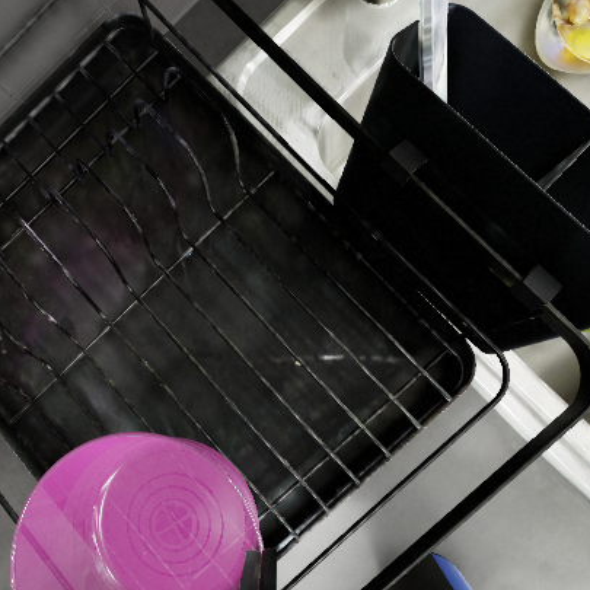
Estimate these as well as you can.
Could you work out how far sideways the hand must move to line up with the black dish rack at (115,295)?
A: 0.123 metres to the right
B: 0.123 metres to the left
B
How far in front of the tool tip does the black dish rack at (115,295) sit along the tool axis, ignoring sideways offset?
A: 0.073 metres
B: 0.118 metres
B
